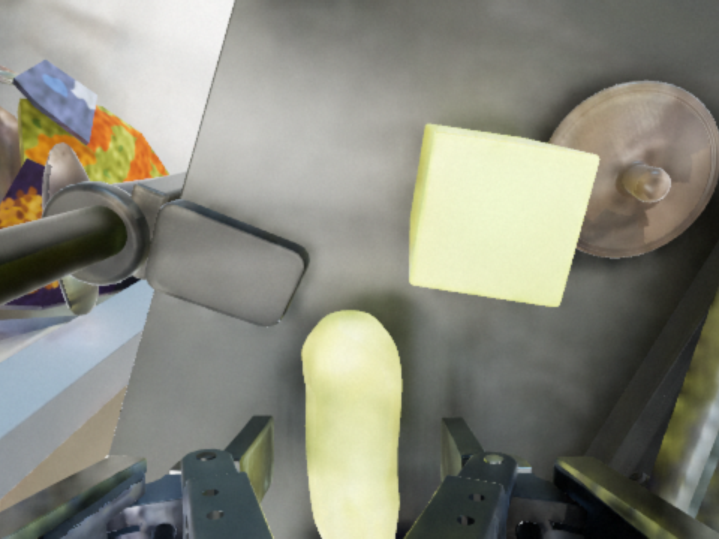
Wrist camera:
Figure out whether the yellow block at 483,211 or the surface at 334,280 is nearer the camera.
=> In the depth comparison of the surface at 334,280 and the yellow block at 483,211, the closer one is the yellow block at 483,211.
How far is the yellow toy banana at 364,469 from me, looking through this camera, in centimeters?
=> Seen from the camera, the yellow toy banana at 364,469 lies at a depth of 14.9 cm.
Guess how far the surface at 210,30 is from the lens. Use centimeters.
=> Relative to the camera, the surface at 210,30 sits at a depth of 82.2 cm.
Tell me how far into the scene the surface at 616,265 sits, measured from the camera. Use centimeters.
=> The camera sees the surface at 616,265 at a depth of 15.1 cm.
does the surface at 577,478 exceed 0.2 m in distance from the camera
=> no
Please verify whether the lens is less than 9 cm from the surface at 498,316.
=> no
